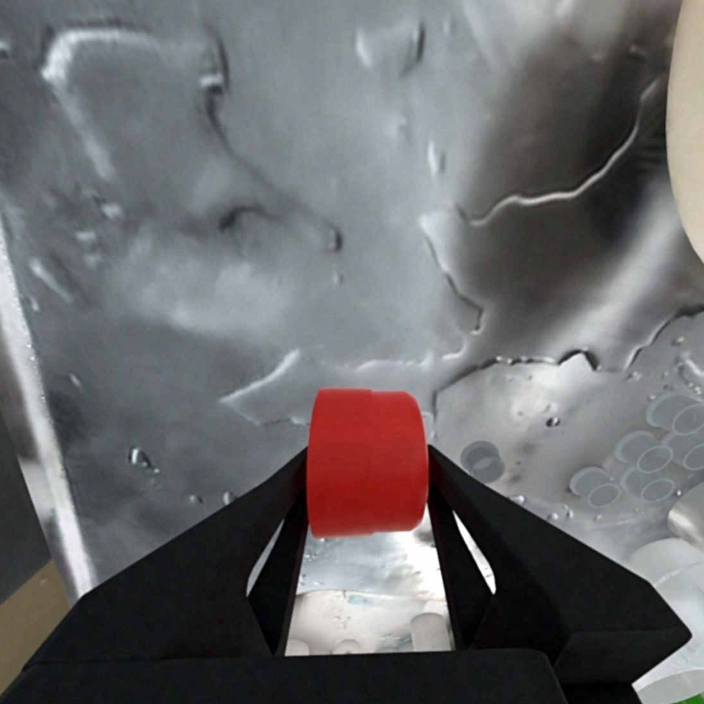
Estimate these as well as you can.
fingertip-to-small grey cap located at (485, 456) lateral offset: right 6 centimetres
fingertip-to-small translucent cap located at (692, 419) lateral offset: right 17 centimetres
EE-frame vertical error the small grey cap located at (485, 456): down 2 centimetres
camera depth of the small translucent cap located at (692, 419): 14 centimetres
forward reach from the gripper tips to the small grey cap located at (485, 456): 2 centimetres
